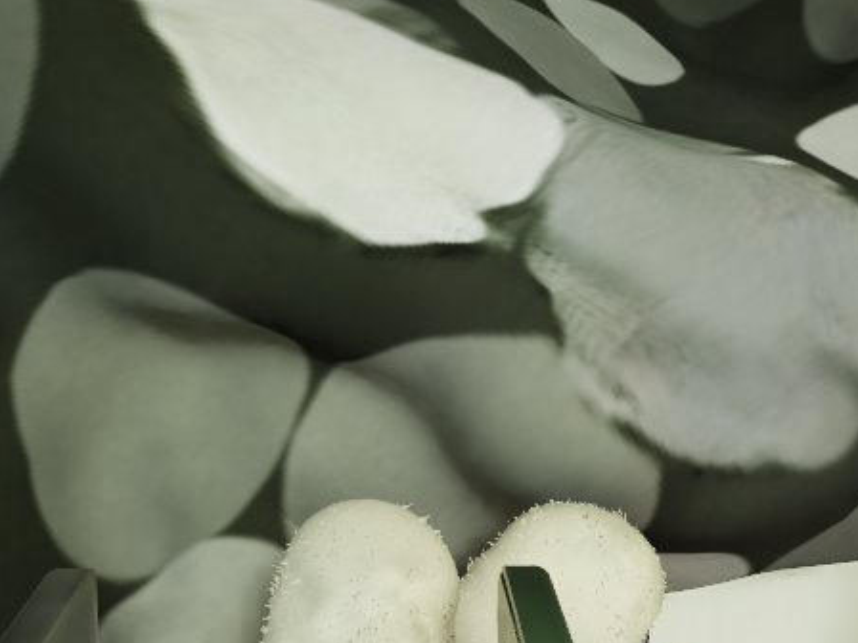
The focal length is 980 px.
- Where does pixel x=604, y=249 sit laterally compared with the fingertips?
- right 6.6 cm
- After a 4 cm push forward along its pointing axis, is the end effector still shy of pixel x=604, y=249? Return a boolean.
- true
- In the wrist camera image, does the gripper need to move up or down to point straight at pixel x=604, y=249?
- up
